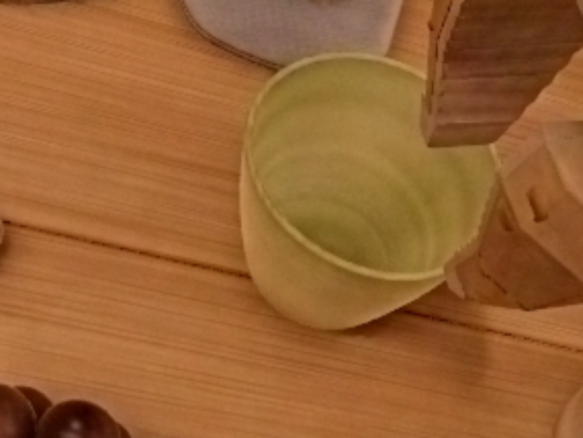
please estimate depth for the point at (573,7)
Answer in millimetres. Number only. 250
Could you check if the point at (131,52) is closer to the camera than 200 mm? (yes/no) no
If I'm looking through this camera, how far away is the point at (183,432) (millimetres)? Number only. 354
